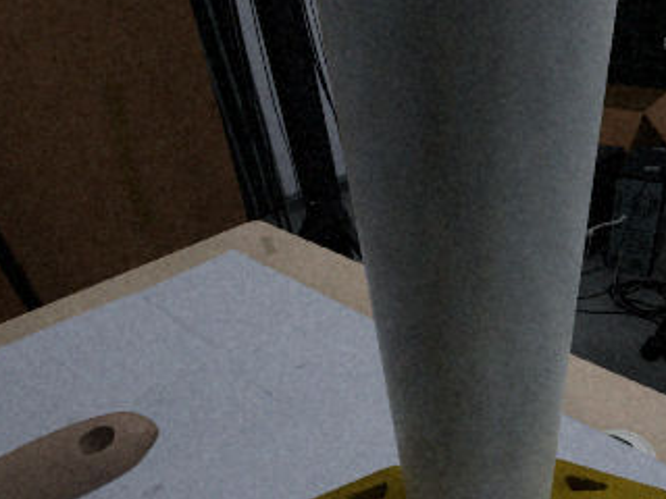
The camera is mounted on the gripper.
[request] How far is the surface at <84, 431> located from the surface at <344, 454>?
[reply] 252 mm or so.
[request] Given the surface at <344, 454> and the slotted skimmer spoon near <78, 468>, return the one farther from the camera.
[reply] The surface at <344, 454> lies farther out.
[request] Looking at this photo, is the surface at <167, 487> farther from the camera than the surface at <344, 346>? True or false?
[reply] False
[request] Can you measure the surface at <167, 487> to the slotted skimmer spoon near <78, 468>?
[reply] Straight line: 255 mm.
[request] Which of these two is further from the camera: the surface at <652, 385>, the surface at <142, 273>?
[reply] The surface at <652, 385>, I'd say.
